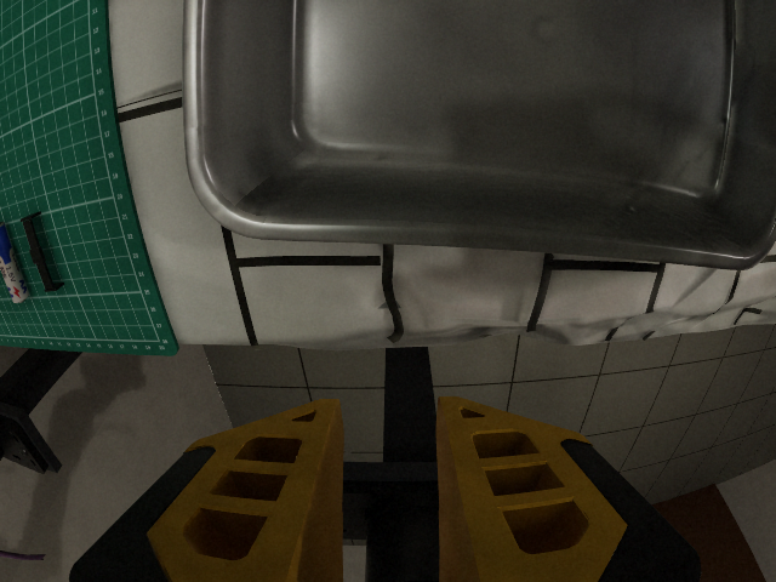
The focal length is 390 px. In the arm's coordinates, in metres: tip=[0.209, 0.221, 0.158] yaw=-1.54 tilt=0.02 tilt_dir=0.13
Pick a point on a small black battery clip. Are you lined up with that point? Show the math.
Small black battery clip: at (38, 258)
Where the gripper would land: (389, 268)
Offset right in the picture ≈ -0.189 m
Offset up in the picture ≈ 0.018 m
Picture right, in the arm's axes = (cos(yaw), sin(yaw)) = (cos(-1.54), sin(-1.54)) = (0.031, -1.000)
Picture up, in the arm's axes = (-sin(yaw), cos(yaw)) = (1.000, 0.031)
Move = offset right × picture right + offset up × picture up = -0.189 × (0.031, -1.000) + 0.018 × (1.000, 0.031) = (0.012, 0.190) m
Goal = tip + move = (0.209, 0.221) + (0.012, 0.190) = (0.221, 0.411) m
Length of the move = √(0.012² + 0.190²) = 0.190 m
Lined up (within 0.02 m)? 0.190 ≥ 0.02, so no
